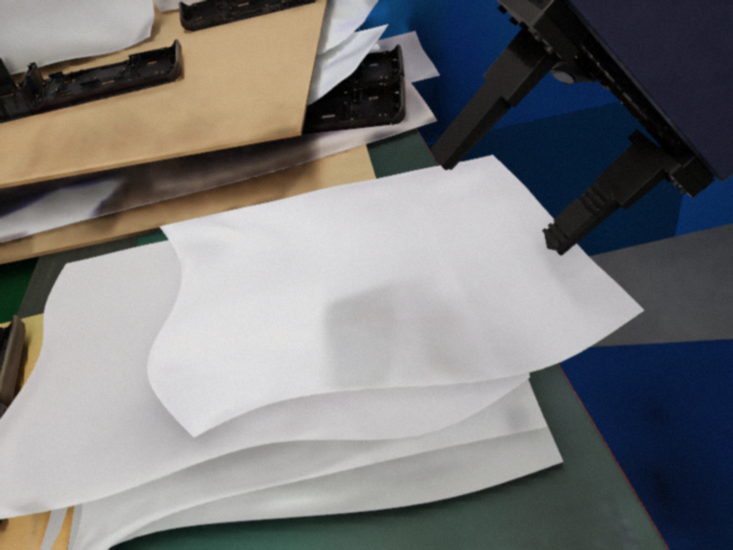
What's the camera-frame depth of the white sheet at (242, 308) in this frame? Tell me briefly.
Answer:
0.354 metres.
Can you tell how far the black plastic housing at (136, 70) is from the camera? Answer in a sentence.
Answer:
The depth is 0.614 metres.
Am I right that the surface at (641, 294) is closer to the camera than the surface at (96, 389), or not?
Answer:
No.
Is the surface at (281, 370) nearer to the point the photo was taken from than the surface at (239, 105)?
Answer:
Yes.
